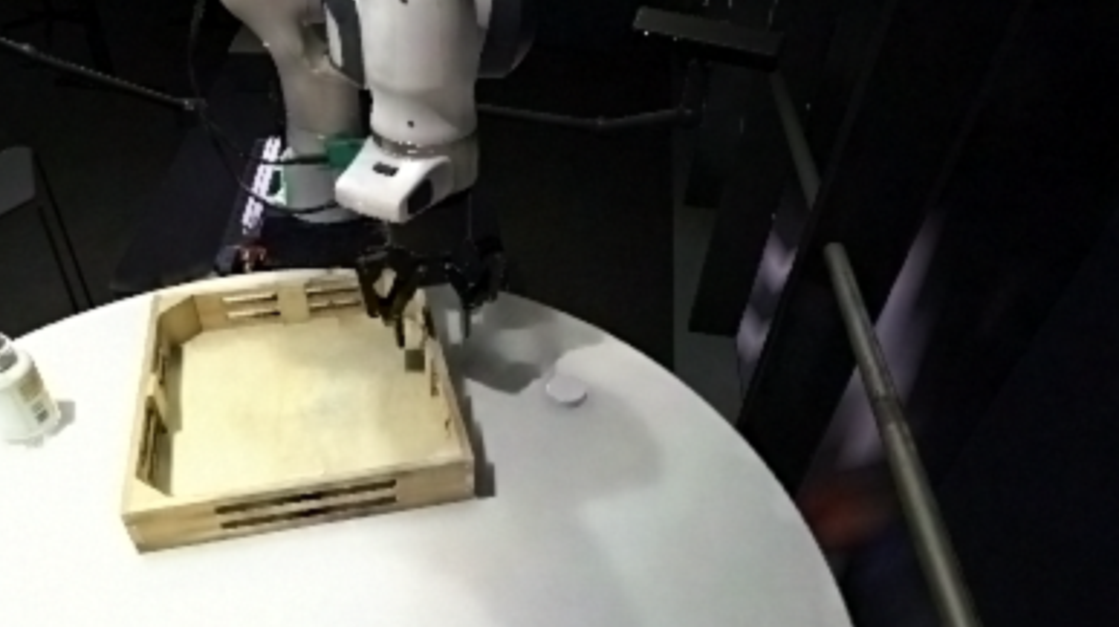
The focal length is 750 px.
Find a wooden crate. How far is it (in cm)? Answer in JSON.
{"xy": [270, 437], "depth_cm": 71.5}
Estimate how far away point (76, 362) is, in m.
0.795
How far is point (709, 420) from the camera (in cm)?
75.0
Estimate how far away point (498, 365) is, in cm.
80.6
